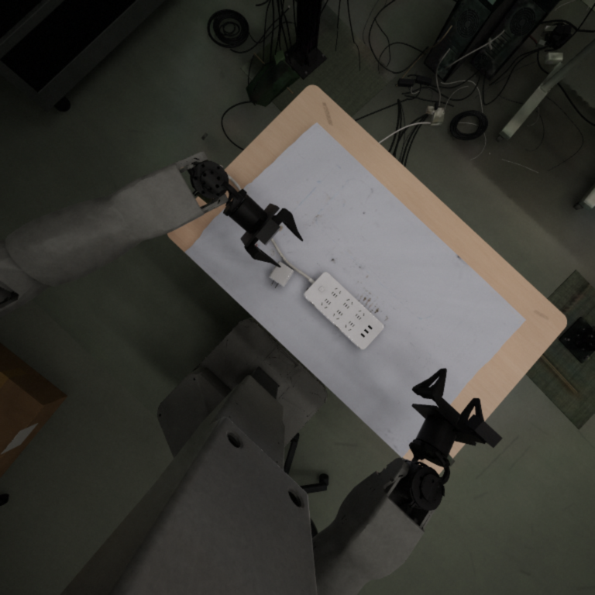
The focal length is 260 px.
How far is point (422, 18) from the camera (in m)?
1.46
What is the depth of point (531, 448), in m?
1.37
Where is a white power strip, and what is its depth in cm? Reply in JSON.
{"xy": [326, 286], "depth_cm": 67.5}
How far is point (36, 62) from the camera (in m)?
1.14
